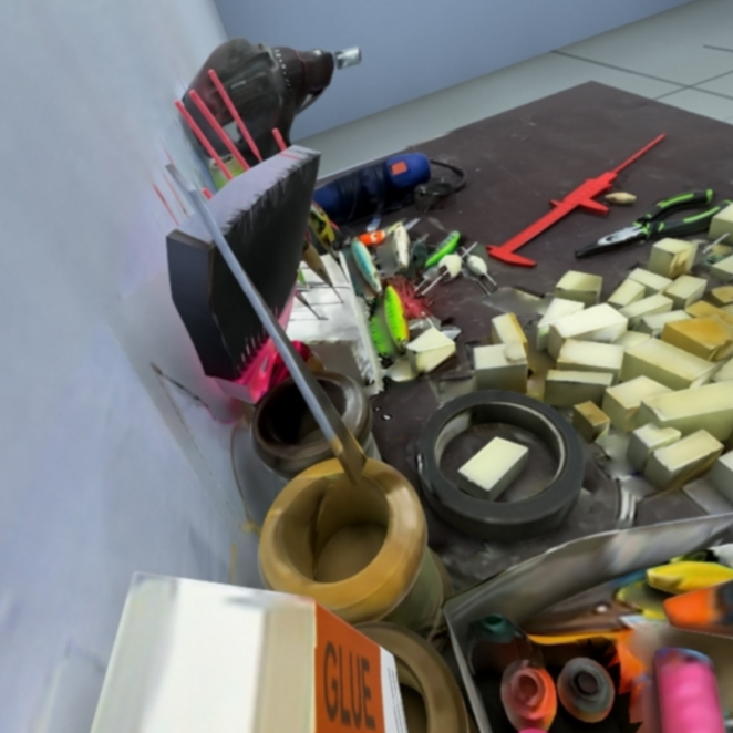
Of the small foam block near (689,456) and the glue carton near (247,684), the camera is closer to the glue carton.
The surface at (264,338) appears at a camera distance of 29.6 centimetres.
distance from the surface at (570,447) to the small foam block near (689,456) is roughly 6.5 centimetres
The glue carton near (247,684) lies at a distance from the black tape roll near (515,524) of about 21.5 centimetres.
Looking through the camera, the surface at (368,699) is about 12.9 centimetres away.
The camera depth at the black tape roll near (515,524) is 27.7 centimetres.
From the look of it, the surface at (330,585) is 19.1 centimetres from the camera.
The surface at (328,483) appears at a camera distance of 23.5 centimetres.
